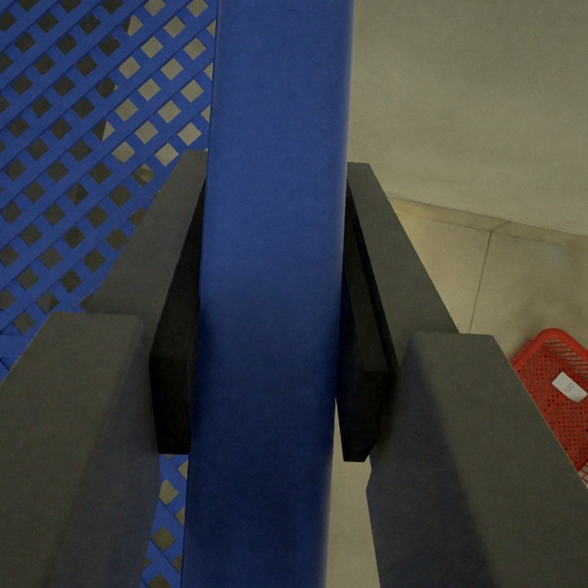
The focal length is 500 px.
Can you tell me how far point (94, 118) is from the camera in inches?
5.46

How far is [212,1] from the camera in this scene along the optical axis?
0.459 feet

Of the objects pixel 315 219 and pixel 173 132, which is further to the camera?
pixel 173 132

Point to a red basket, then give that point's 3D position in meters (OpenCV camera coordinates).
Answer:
[577, 392], at (0.546, 0.190, 0.967)

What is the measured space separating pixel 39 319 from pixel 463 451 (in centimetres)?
13.4

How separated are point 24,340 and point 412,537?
13.0 centimetres

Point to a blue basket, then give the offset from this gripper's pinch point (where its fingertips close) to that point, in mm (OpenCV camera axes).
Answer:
(248, 441), offset (-1, 28, -36)

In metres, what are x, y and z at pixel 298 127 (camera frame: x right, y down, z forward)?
(0.000, -0.015, 0.046)

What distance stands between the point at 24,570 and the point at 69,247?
129mm

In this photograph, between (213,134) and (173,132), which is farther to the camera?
(173,132)

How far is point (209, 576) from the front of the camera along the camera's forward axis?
4.4cm

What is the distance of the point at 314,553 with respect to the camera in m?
0.04

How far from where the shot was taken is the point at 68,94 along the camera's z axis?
13.9cm

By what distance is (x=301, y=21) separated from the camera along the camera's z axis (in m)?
0.05

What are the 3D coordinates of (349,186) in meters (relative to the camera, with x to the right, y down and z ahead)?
(0.008, -0.015, 0.071)

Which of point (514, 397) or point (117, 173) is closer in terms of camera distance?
point (514, 397)

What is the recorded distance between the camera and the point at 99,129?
312mm

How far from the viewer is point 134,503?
0.04 meters
